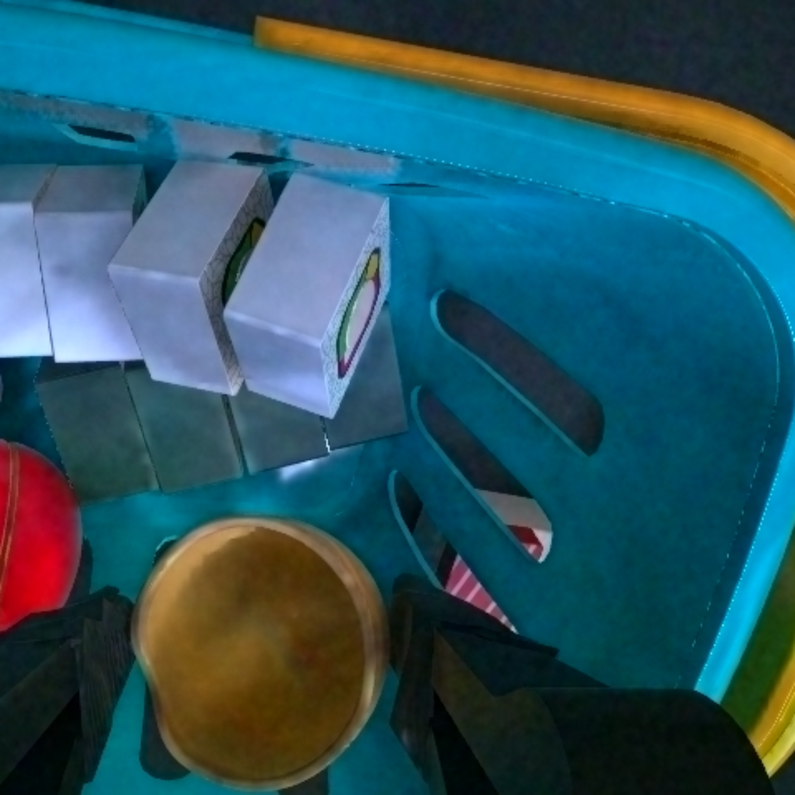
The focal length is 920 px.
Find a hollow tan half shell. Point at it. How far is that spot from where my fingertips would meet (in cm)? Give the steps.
Where the fingertips would meet: pixel (261, 610), depth: about 16.4 cm
Hollow tan half shell: pixel (259, 593), depth: about 17.6 cm
Ahead = object depth - fingertip depth = 17.6 - 16.4 = 1.2 cm
Right of the fingertips: about -0.1 cm
Down from the fingertips: about 0.0 cm
Distance = sqrt(ahead^2 + right^2 + down^2) = sqrt(1.2^2 + (-0.1)^2 + 0.0^2) = 1.2 cm
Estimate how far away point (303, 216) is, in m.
0.19
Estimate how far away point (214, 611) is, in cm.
17.2
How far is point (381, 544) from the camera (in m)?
0.28
